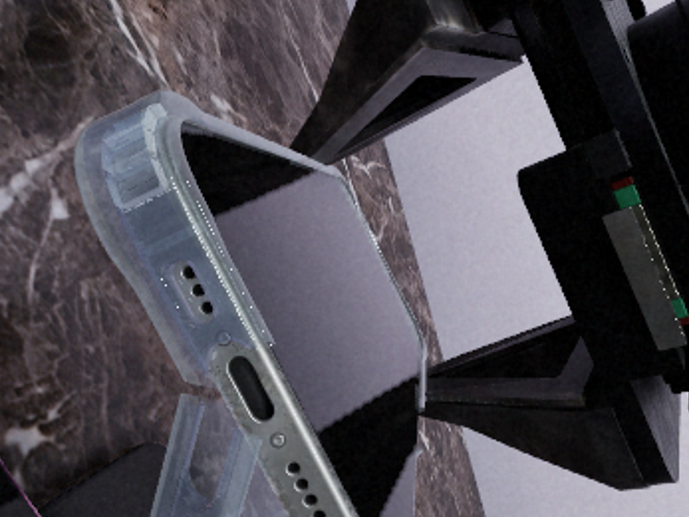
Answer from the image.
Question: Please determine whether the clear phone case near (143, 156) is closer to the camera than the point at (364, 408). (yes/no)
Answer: Yes

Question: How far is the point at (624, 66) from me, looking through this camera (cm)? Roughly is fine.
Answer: 9 cm

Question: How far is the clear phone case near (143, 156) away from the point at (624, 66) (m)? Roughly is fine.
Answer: 0.08 m

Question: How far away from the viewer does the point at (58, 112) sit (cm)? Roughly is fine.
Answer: 23 cm

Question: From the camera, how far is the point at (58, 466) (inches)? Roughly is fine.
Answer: 8 in

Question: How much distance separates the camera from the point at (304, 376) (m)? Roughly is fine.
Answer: 0.07 m

